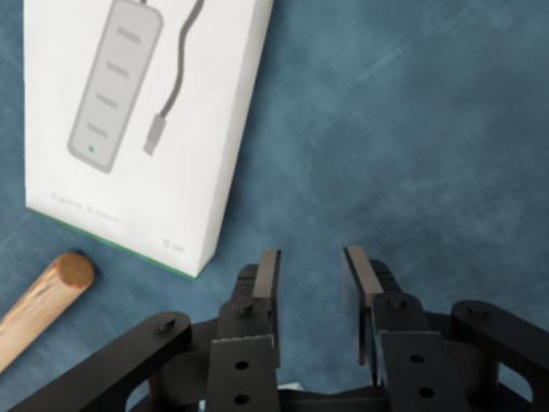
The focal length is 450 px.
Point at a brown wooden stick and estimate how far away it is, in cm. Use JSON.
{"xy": [62, 284], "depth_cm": 27.0}
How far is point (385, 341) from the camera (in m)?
0.088
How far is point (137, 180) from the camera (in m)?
0.226
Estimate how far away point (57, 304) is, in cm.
28.3
